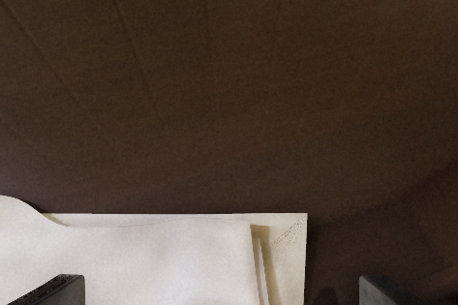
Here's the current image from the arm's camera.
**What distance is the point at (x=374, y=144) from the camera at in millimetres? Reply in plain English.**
141 mm from the camera.

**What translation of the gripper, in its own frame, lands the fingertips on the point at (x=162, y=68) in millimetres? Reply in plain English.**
It needs 36 mm to the left, 98 mm up and 56 mm forward.

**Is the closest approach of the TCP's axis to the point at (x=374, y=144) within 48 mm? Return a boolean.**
False

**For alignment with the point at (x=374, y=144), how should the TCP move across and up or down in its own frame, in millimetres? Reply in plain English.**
Aligning the claw with the point at (x=374, y=144) in gripper coordinates takes 69 mm to the right and 55 mm up.

